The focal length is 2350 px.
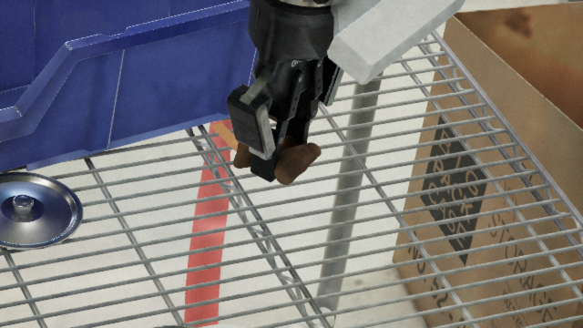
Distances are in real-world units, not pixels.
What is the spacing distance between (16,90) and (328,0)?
16.07 inches

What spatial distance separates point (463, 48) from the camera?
278.0 centimetres

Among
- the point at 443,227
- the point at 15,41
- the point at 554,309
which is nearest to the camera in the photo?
the point at 15,41

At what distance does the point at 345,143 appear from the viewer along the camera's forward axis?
6.717 ft

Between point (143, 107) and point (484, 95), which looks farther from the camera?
point (484, 95)

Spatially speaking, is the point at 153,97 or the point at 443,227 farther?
the point at 443,227

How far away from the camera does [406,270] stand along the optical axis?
299.4cm

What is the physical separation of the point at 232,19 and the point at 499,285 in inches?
34.78

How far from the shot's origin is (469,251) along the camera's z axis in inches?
76.90

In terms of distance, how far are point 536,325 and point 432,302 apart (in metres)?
1.04

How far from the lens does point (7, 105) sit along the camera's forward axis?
2.01 meters

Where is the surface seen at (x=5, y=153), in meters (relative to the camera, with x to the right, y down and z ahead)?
(-0.234, -0.009, 1.926)

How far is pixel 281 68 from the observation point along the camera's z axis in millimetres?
1776

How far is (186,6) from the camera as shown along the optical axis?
6.858 feet

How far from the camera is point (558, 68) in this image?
9.595 feet

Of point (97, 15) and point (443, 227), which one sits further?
point (443, 227)

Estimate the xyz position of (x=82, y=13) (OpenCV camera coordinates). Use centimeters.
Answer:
(-18.0, -13.0, 202.4)

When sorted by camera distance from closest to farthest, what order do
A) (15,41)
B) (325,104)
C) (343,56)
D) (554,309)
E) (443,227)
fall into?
(343,56)
(325,104)
(15,41)
(554,309)
(443,227)

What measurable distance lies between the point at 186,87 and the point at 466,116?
848 mm

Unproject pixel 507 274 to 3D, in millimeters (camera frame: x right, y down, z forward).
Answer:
(250, 128, 2719)

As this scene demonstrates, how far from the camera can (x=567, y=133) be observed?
2550mm

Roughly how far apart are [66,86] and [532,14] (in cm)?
106.1

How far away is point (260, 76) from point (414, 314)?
0.799ft
